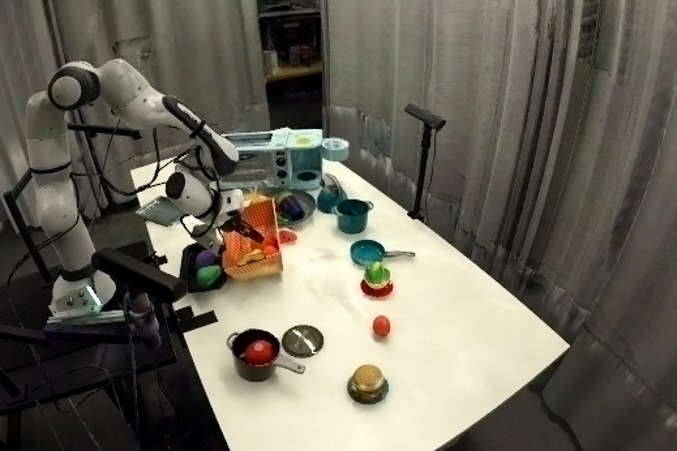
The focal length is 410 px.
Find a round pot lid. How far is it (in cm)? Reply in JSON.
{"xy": [292, 344], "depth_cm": 103.5}
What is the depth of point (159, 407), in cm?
175.4
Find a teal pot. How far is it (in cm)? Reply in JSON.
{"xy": [346, 210], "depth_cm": 145.7}
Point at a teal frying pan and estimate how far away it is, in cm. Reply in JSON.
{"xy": [360, 250], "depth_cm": 132.6}
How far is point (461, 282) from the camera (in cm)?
116.8
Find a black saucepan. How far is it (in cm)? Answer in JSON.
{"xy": [262, 373], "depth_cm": 92.5}
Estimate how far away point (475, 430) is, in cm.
150.7
